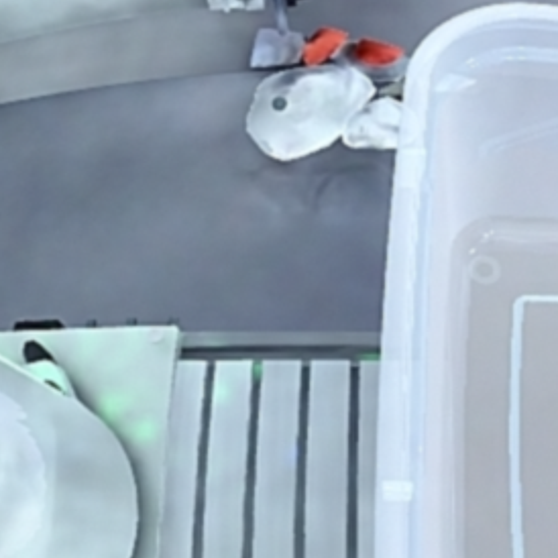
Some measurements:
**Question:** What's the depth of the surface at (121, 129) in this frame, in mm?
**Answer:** About 1554mm.

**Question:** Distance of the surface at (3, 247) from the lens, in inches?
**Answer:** About 57.2in.

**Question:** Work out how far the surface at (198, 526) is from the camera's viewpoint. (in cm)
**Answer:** About 35.5cm.

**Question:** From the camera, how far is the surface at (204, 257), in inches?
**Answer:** About 52.6in.

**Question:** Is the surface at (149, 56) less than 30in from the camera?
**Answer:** No.

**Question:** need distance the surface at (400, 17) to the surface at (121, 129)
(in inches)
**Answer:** About 29.7in.

